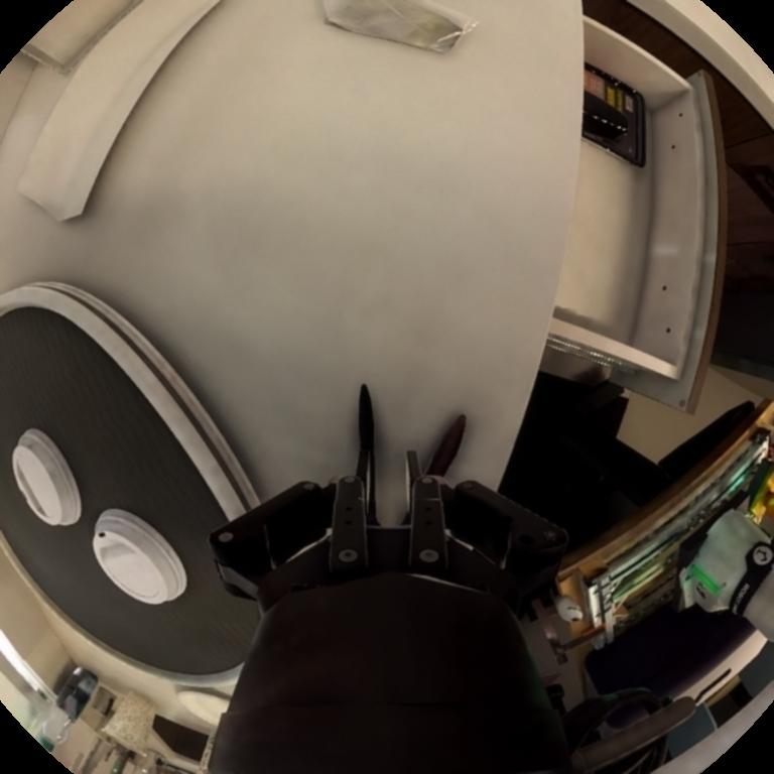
**Question:** Going 3cm along the direction the fingers point: short of the spot at pixel [495, 306] still? Write 1 for yes and 0 for no.
**Answer:** 0

**Question:** is it lined up with the dark plastic knife near [450, 446] within 2cm or not
Write 1 for yes and 0 for no.
**Answer:** 0

**Question:** Along the approach direction, how far is the dark plastic knife near [450, 446] past the fingertips?
**Answer:** ~0.8cm

**Question:** gripper to the white folded paper sheet near [91, 137] move?? left right up down fwd back
**Answer:** left by 24.1cm, up by 25.5cm, forward by 0.8cm

**Question:** Is the spot at pixel [196, 312] left or right of the gripper, and by how much?
**Answer:** left by 12.1cm

**Question:** I need to point straight at the spot at pixel [495, 306]. How much left/right, how much up/down?
**Answer:** right by 6.3cm, up by 9.3cm

